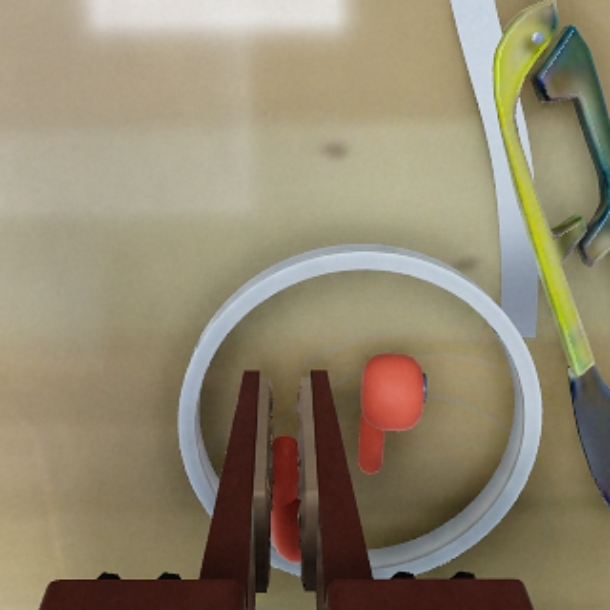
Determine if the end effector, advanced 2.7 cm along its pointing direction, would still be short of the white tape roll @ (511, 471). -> No
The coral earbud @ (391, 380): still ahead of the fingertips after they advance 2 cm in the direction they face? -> No
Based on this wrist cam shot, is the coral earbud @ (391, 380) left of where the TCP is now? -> No
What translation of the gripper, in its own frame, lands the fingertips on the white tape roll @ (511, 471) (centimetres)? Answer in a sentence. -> The gripper should go 5.5 cm to the right, 2.2 cm down and 1.1 cm forward.
